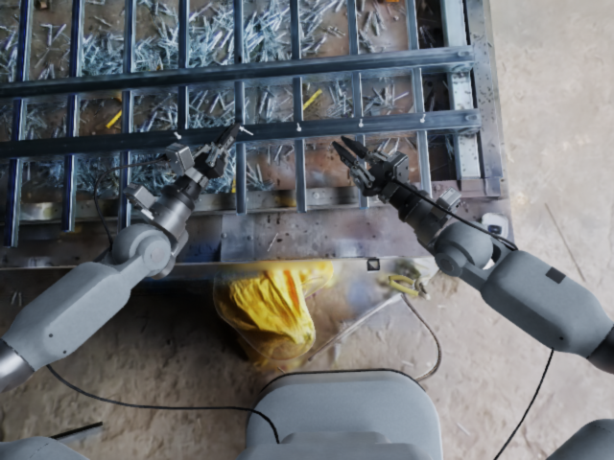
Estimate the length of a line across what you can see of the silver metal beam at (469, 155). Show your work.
Real span: about 4.9 cm
Endpoints: (454, 157), (478, 155)
Span in the image = sqrt((478 - 454)^2 + (157 - 155)^2) = 24 px
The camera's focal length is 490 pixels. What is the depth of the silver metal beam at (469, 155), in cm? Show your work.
Depth = focal length * real span / span in the image = 490 * 4.9 / 24 = 100.0 cm
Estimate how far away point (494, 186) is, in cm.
101.9
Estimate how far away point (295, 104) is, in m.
1.05
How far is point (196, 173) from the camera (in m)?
0.89
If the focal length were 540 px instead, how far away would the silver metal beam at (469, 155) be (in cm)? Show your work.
Depth = focal length * real span / span in the image = 540 * 4.9 / 24 = 110.2 cm
